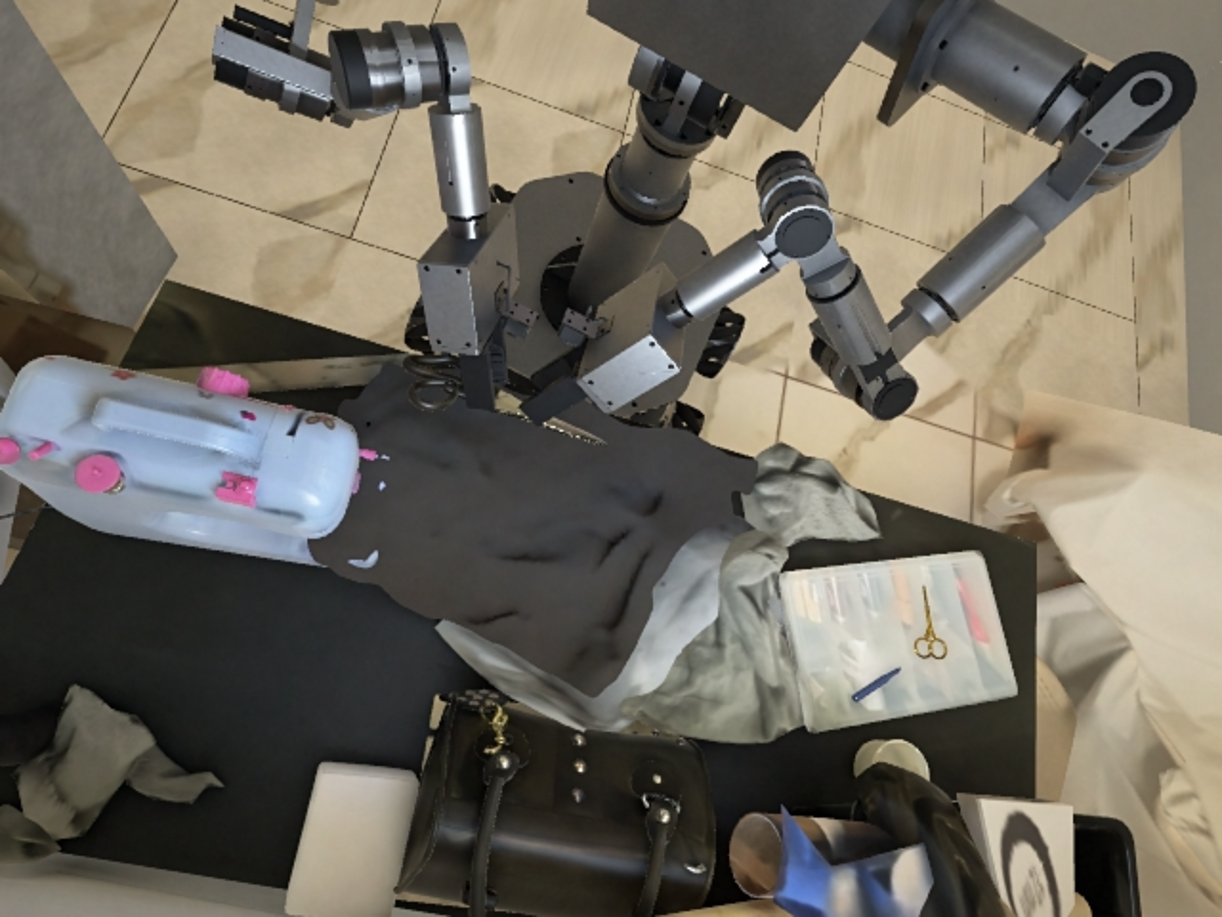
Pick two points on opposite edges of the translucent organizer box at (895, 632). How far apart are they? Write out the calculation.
True size ≈ 18.4 cm
Edge pixels: (883, 561), (910, 714)
Apparent size = √((910 - 883)² + (714 - 561)²) = 155 px
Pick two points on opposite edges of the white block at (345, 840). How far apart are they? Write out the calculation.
True size ≈ 9.7 cm
Edge pixels: (302, 832), (404, 853)
Apparent size = √((404 - 302)² + (853 - 832)²) = 104 px
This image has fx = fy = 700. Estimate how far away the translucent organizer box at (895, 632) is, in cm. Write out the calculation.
Distance = focal length · true size / apparent size = 700 · 18.4 / 155 = 83.1 cm
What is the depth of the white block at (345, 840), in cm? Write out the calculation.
Distance = focal length · true size / apparent size = 700 · 9.7 / 104 = 65.3 cm
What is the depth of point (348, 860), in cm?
66.3
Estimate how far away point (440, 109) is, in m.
0.554
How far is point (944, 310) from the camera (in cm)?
77.8
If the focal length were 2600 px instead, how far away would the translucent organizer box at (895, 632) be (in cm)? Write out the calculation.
Distance = focal length · true size / apparent size = 2600 · 18.4 / 155 = 308.6 cm
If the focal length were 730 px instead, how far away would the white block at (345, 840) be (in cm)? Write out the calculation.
Distance = focal length · true size / apparent size = 730 · 9.7 / 104 = 68.1 cm
